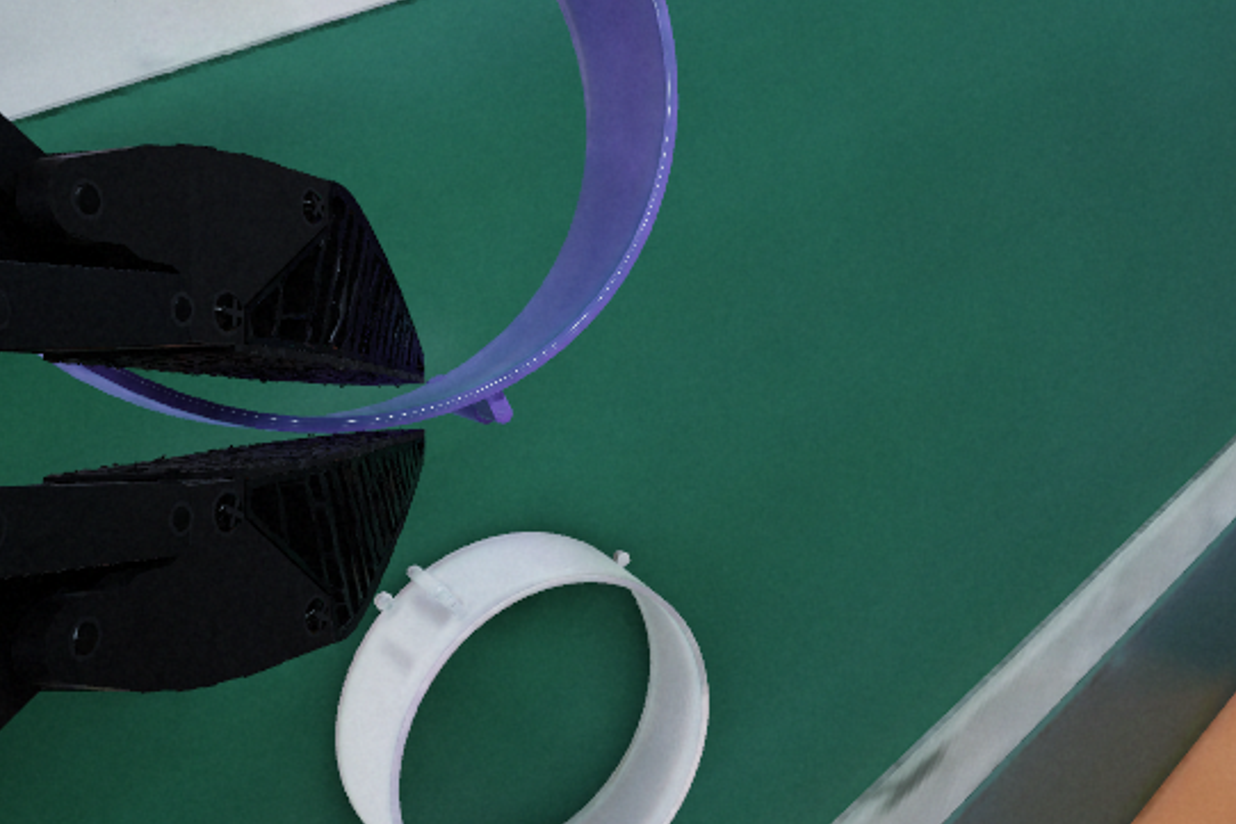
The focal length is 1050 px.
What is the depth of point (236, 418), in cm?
15.8
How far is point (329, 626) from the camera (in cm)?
14.6
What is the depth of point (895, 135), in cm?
49.8
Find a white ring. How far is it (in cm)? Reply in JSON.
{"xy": [637, 800], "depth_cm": 40.8}
